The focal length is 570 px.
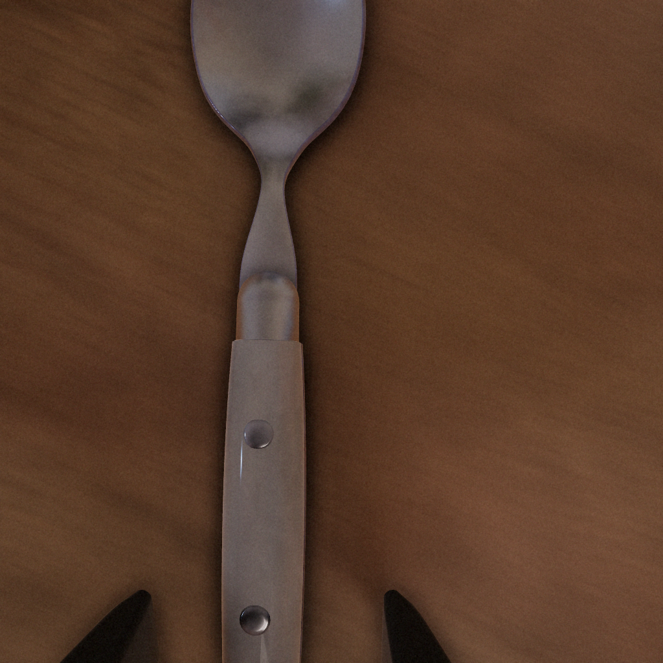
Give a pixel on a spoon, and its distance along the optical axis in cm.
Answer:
(317, 57), 11.7 cm

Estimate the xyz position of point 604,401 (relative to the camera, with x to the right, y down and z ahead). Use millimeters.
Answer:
(55, 14, 116)

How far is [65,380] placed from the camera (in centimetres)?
11.5

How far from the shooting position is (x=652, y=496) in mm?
115

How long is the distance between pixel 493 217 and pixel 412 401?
0.136 ft

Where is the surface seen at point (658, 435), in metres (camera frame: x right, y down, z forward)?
(0.066, 0.021, 0.116)

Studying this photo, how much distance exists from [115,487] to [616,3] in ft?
0.474

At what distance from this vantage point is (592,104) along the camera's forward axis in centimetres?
12.0

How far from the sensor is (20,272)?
0.383 ft

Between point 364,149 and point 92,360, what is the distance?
7.0cm

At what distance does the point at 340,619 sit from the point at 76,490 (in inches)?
2.29

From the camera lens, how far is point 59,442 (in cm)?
11.5

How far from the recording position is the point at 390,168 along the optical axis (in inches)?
4.68

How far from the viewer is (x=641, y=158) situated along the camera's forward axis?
0.119 m

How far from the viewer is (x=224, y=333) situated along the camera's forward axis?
0.382ft
